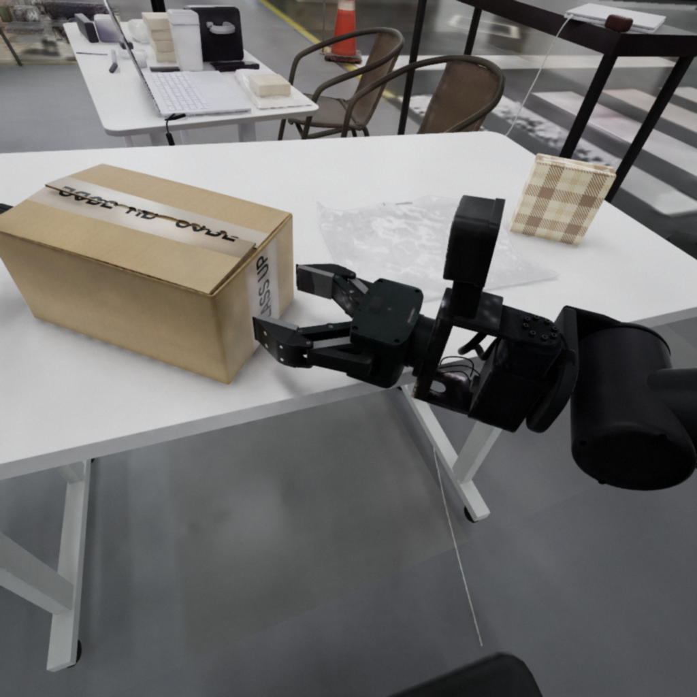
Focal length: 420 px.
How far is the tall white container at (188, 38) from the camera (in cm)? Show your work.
Actual span ≈ 8.6 cm
Edges: (173, 40), (200, 38)
Span in the image = √((200 - 173)² + (40 - 38)²) = 27 px
Distance from the camera = focal length · actual span / span in the image = 420 · 8.6 / 27 = 133.8 cm
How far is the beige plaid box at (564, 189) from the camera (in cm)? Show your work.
Actual span ≈ 10.8 cm
Edges: (553, 240), (571, 159)
Span in the image = √((571 - 553)² + (240 - 159)²) = 83 px
Distance from the camera = focal length · actual span / span in the image = 420 · 10.8 / 83 = 54.7 cm
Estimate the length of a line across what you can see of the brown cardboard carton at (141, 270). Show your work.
Actual span ≈ 17.2 cm
Edges: (120, 347), (168, 179)
Span in the image = √((168 - 120)² + (347 - 179)²) = 175 px
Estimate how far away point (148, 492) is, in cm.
110.7
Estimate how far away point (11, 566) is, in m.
0.671
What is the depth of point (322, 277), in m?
0.395
